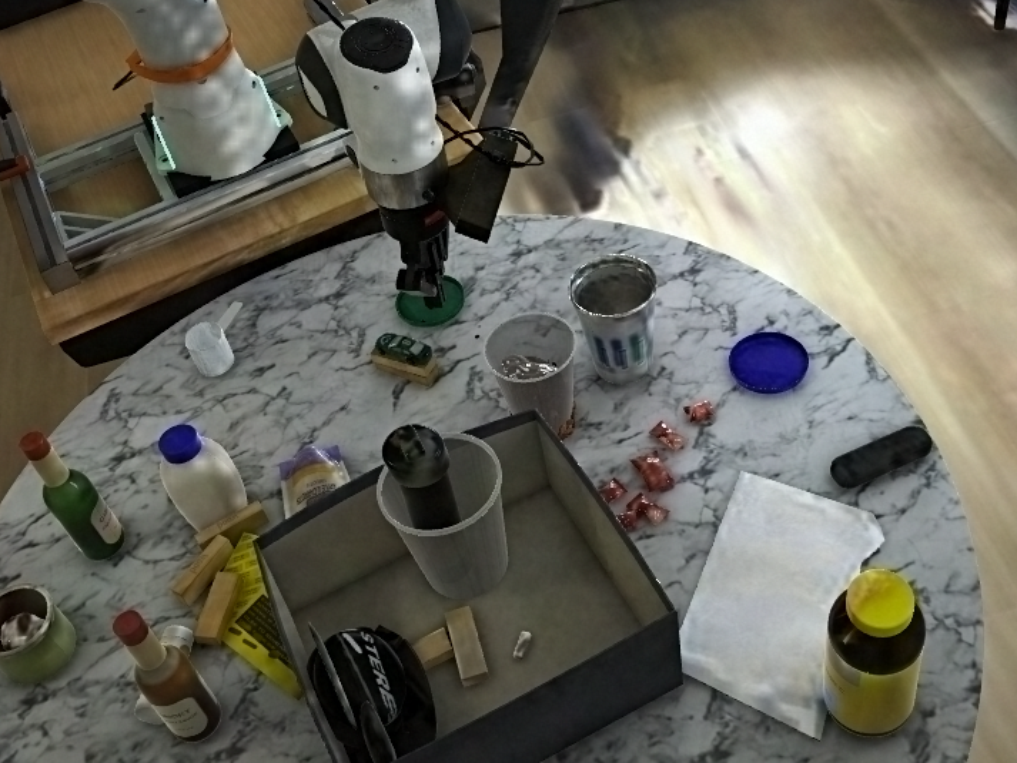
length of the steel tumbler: 0.15 m
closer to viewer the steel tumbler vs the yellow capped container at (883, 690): the yellow capped container
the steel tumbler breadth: 0.08 m
